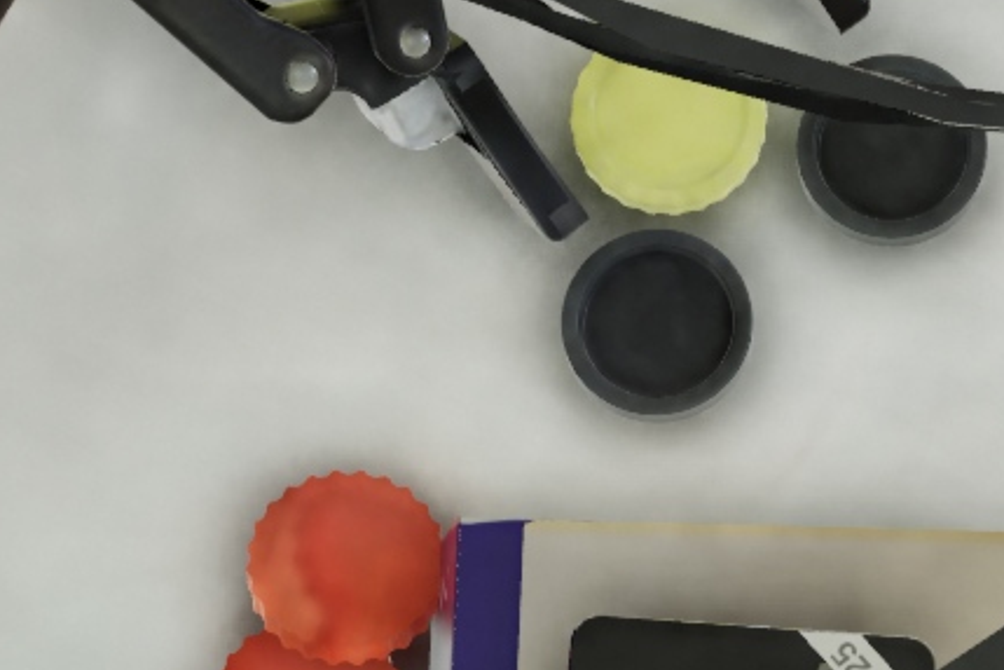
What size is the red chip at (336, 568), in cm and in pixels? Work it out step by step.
True size ≈ 3.1 cm
Edges: (245, 568), (439, 568)
Apparent size = 439 − 245 = 194 px
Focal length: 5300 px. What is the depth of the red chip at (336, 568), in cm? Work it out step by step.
Depth = focal length × true size ÷ apparent size = 5300 × 3.1 ÷ 194 = 84.7 cm
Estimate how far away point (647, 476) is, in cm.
87.4
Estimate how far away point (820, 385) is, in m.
0.88
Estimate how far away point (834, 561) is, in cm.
83.9
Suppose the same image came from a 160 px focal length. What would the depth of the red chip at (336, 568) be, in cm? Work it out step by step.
Depth = focal length × true size ÷ apparent size = 160 × 3.1 ÷ 194 = 2.6 cm
